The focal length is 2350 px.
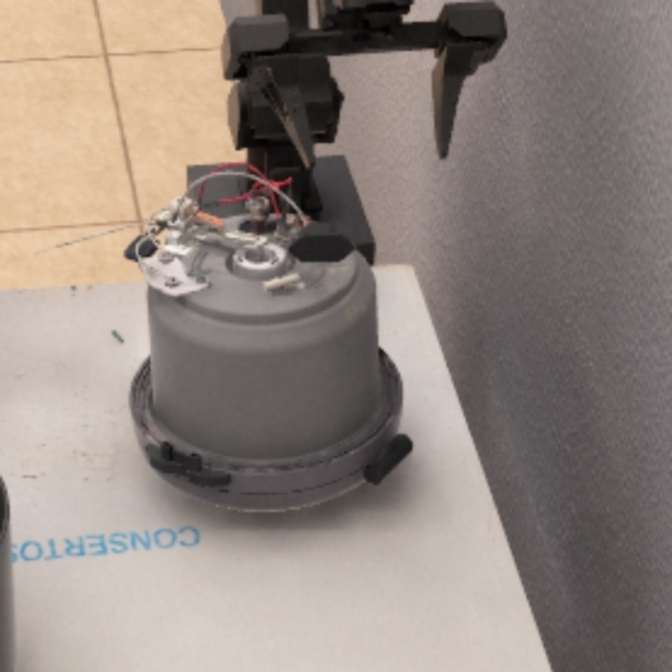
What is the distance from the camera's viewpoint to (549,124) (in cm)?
179.0

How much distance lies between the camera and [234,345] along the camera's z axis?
1.578 m

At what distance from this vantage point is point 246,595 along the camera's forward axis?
1.604 m

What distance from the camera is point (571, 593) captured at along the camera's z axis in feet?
6.047

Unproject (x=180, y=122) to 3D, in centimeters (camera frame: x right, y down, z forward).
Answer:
(-22.3, -30.6, 336.1)

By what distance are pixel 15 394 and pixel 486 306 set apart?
46.6 cm

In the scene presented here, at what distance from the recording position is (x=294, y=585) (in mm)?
1614

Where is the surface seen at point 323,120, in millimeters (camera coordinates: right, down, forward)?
(-10, -176, 1906)

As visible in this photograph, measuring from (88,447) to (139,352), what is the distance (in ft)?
0.398

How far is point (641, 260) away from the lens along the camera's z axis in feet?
5.209

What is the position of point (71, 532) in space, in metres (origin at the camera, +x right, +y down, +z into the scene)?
(-0.186, 0.138, 1.650)

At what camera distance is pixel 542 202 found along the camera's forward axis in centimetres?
183.1

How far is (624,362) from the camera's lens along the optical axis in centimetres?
164.7

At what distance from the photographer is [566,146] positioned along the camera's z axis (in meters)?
1.748
